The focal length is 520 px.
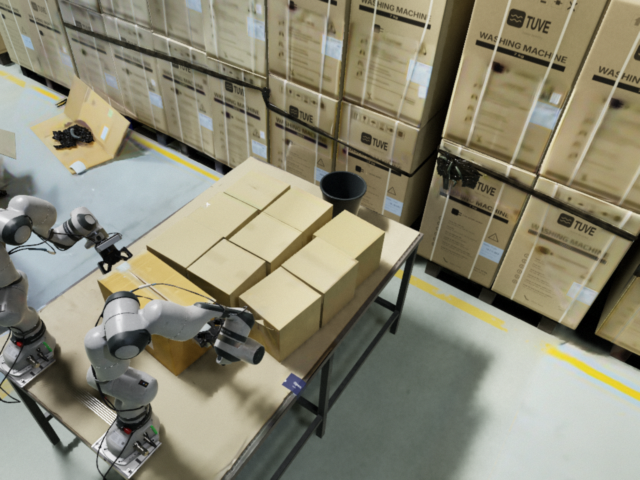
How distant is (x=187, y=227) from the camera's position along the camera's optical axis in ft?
8.385

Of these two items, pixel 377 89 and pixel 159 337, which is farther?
pixel 377 89

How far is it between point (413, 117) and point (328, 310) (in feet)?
4.762

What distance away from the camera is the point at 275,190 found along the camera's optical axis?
2.787m

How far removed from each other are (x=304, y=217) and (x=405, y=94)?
1.104 metres

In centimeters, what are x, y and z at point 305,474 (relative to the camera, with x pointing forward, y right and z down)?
(287.0, -7.8, 129.1)

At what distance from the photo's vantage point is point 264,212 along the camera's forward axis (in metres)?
2.656

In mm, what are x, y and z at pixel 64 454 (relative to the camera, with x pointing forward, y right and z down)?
(2882, -1418, 1186)

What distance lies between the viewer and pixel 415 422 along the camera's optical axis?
312.1 cm

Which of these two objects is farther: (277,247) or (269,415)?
(277,247)

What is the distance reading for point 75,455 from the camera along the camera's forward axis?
2.878 m

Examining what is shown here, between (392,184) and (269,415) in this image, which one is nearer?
(269,415)

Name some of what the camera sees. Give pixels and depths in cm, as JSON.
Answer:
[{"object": "brown carton", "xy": [325, 273], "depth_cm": 236.7}]

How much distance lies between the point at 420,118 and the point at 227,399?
2008 millimetres

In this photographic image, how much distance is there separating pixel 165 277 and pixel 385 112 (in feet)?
5.878

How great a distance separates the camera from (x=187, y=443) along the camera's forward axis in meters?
2.032

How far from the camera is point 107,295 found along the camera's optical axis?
7.444 ft

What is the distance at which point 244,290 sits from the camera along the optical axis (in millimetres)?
2360
